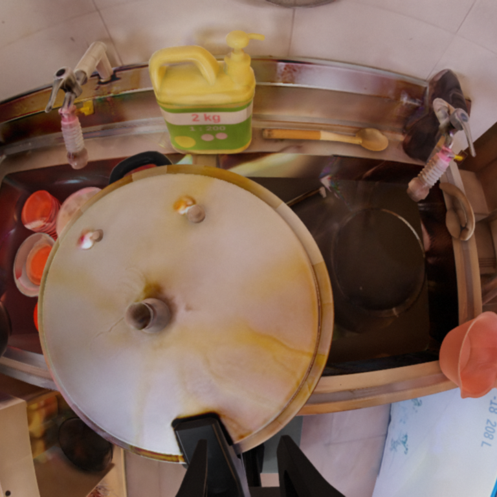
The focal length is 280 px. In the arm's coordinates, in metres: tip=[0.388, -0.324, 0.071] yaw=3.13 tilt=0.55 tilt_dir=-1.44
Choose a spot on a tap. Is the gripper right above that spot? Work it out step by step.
Tap: at (440, 165)
Spot straight below the gripper: (240, 380)
Offset right in the image: about 0.318 m
Offset up in the image: about 0.252 m
Image right, in the arm's axes = (cos(yaw), sin(yaw)) = (cos(3.13), sin(3.13)) = (-1.000, 0.012)
Image up, in the arm's axes = (-sin(yaw), cos(yaw)) = (-0.012, -1.000)
Move = offset right * image right + offset up * image up = 0.318 * (-1.000, 0.012) + 0.252 * (-0.012, -1.000) = (-0.321, -0.248) m
New position = tip + move = (0.388, -0.324) + (-0.321, -0.248) = (0.067, -0.572) m
Length of the move = sqrt((-0.321)^2 + (-0.248)^2) = 0.406 m
Lined up (within 0.02 m)? 0.406 >= 0.02, so no
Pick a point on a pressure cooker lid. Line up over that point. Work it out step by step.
Pressure cooker lid: at (220, 247)
Spot straight below the gripper: (240, 380)
Offset right in the image: about -0.016 m
Offset up in the image: about 0.113 m
Image right, in the arm's axes = (cos(yaw), sin(yaw)) = (cos(3.13), sin(3.13)) = (-1.000, 0.012)
Image up, in the arm's axes = (-sin(yaw), cos(yaw)) = (-0.012, -1.000)
Move = offset right * image right + offset up * image up = -0.016 * (-1.000, 0.012) + 0.113 * (-0.012, -1.000) = (0.015, -0.113) m
New position = tip + move = (0.388, -0.324) + (0.015, -0.113) = (0.403, -0.437) m
Length of the move = sqrt(0.015^2 + (-0.113)^2) = 0.114 m
Lined up to begin with (within 0.02 m)? 0.114 >= 0.02, so no
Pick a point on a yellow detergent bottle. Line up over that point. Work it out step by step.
Yellow detergent bottle: at (206, 116)
Spot straight below the gripper: (240, 380)
Offset right in the image: about -0.042 m
Offset up in the image: about 0.347 m
Image right, in the arm's axes = (cos(yaw), sin(yaw)) = (cos(3.13), sin(3.13)) = (-1.000, 0.012)
Image up, in the arm's axes = (-sin(yaw), cos(yaw)) = (-0.012, -1.000)
Move = offset right * image right + offset up * image up = -0.042 * (-1.000, 0.012) + 0.347 * (-0.012, -1.000) = (0.038, -0.348) m
New position = tip + move = (0.388, -0.324) + (0.038, -0.348) = (0.426, -0.672) m
Length of the move = sqrt(0.038^2 + (-0.348)^2) = 0.350 m
Lined up to begin with (within 0.02 m)? 0.350 >= 0.02, so no
